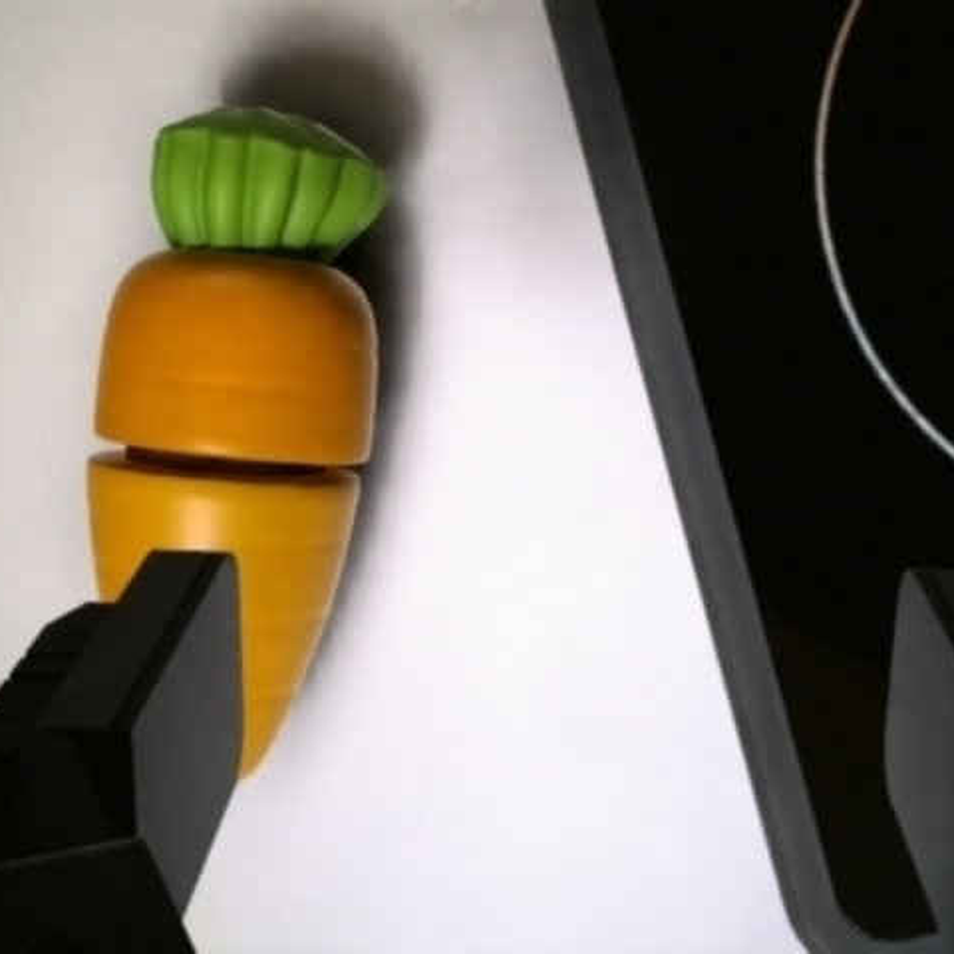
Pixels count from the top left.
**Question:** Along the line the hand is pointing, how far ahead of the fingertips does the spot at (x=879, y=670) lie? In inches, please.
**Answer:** 3.3 inches

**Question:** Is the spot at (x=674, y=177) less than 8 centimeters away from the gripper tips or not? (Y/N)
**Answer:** N

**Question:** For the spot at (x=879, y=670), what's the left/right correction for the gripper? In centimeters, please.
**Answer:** right by 4.4 centimeters

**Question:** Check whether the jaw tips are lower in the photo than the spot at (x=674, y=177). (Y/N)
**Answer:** Y

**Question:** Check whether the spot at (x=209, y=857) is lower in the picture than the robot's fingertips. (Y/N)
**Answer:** Y

